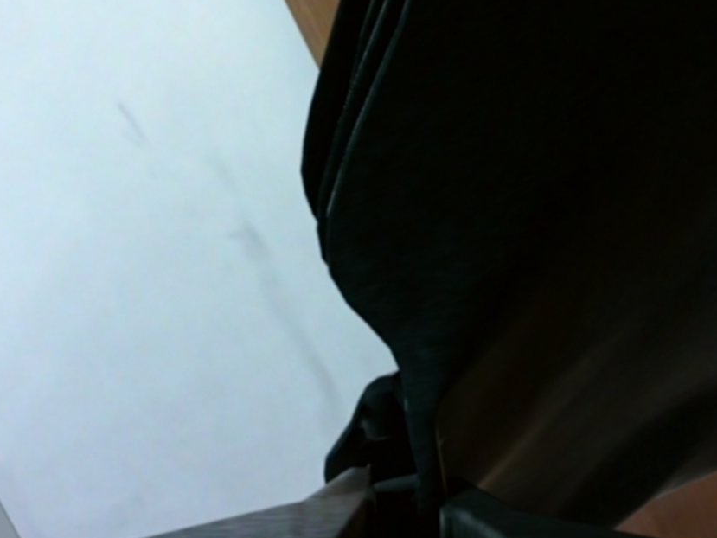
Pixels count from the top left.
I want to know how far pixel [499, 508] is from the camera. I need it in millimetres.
Seen from the camera, pixel [499, 508] lies at a depth of 85 millimetres.
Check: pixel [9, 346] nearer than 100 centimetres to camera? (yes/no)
Yes
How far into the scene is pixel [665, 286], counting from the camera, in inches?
Pixel [665, 286] is at a depth of 5.6 inches.
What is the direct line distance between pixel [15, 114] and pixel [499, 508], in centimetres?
The vector from pixel [15, 114] to pixel [499, 508] has a length of 54.0 centimetres.
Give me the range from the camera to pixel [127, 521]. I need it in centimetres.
The estimated depth of pixel [127, 521] from the camera is 53.4 centimetres.
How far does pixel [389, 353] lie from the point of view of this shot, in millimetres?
Seen from the camera, pixel [389, 353] lies at a depth of 638 millimetres.
